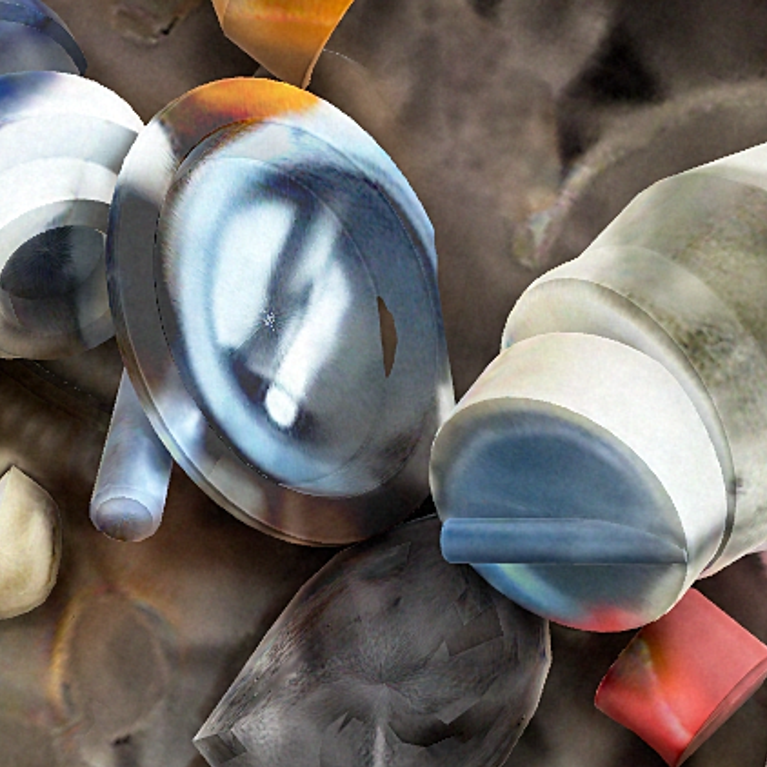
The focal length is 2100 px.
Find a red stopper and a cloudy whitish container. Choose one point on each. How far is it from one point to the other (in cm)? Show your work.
Red stopper: at (700, 671), depth ≈ 47.8 cm
Cloudy whitish container: at (698, 318), depth ≈ 46.0 cm
Difference across the image ≈ 7.9 cm
Depth difference = 47.8 - 46.0 = 1.8 cm
Total distance = sqrt(difference across the image^2 + depth difference^2) = sqrt(7.9^2 + 1.8^2) = 8.1 cm
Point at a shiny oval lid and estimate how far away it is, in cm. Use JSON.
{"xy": [219, 320], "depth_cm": 51.0}
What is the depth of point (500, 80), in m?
0.578
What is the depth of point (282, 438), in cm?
51.6
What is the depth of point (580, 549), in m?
0.461
